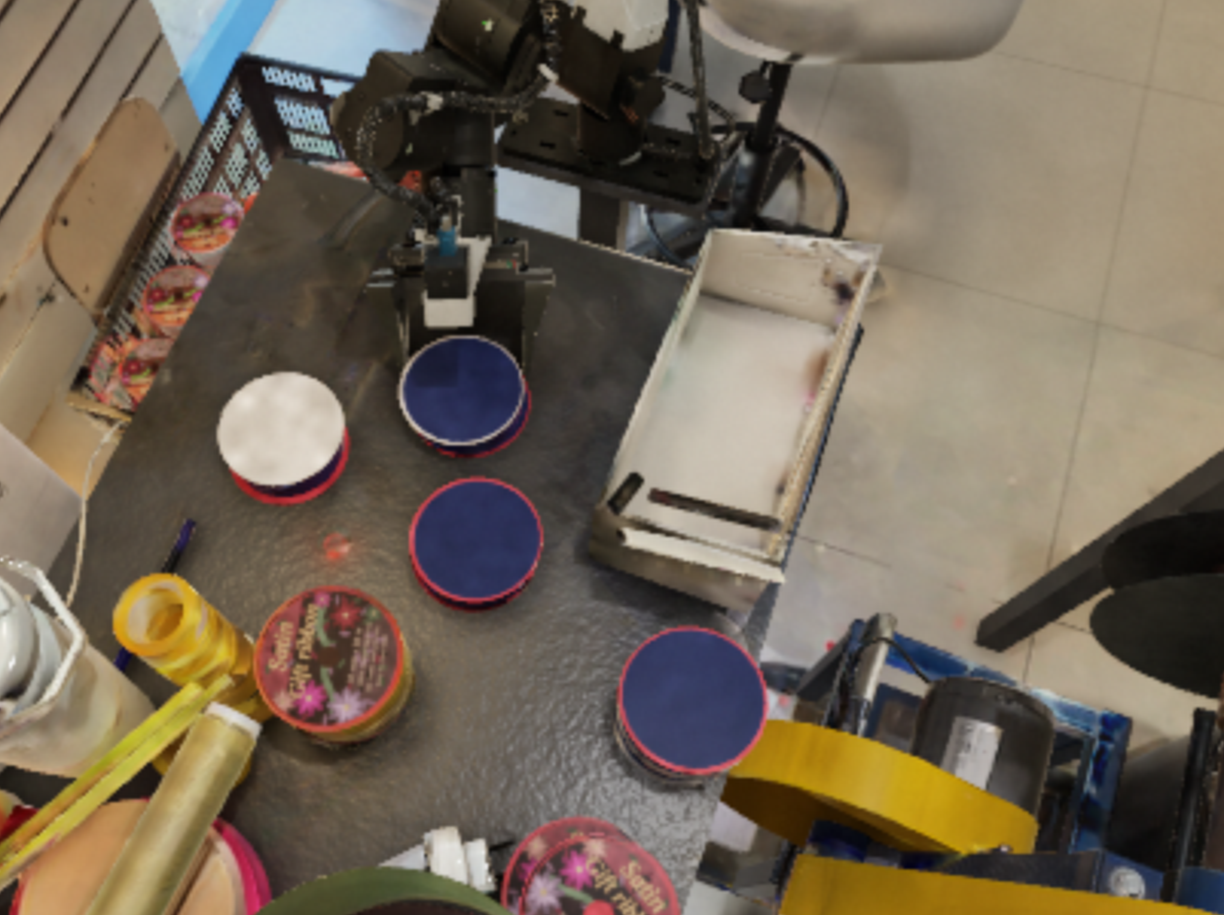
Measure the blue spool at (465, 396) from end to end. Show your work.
Actual size: about 10.2 cm
Opposite edges: (419, 350), (511, 442)
Size in pixels = sqrt((511 - 419)^2 + (442 - 350)^2) = 130 px
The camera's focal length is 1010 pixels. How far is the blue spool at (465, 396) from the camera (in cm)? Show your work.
Distance from the camera = focal length * actual size / size in pixels = 1010 * 10.2 / 130 = 79.2 cm
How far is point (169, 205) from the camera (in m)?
1.359
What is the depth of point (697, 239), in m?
1.775
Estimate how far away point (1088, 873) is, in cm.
69.0
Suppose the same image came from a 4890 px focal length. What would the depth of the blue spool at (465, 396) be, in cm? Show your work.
Distance from the camera = focal length * actual size / size in pixels = 4890 * 10.2 / 130 = 383.7 cm
